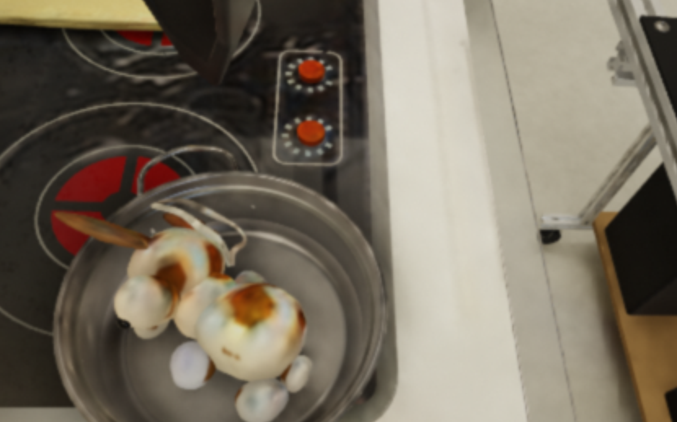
How far apart are the spot at (211, 307) and the spot at (176, 90) in real space, point to point?
Answer:
about 126 millimeters
I'd like to know which is nearer the camera: the spot at (351, 33) or the spot at (211, 307).
Answer:
the spot at (211, 307)
What's the camera's distance to the spot at (467, 134)?
Answer:
about 267 millimeters
